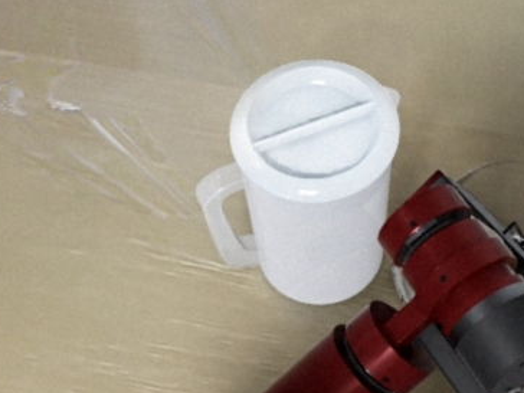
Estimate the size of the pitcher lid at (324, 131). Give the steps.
Physical size ≈ 13.4 cm
Opposite edges: (230, 131), (400, 131)
Size in pixels = 400 - 230 = 170 px
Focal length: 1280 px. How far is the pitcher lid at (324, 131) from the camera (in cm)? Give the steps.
Distance from the camera = focal length × physical size / size in pixels = 1280 × 13.4 / 170 = 100.9 cm
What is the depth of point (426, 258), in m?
0.742
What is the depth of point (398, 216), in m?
0.753
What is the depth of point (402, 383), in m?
0.762
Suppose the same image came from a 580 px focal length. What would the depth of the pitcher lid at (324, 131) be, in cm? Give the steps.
Distance from the camera = focal length × physical size / size in pixels = 580 × 13.4 / 170 = 45.7 cm
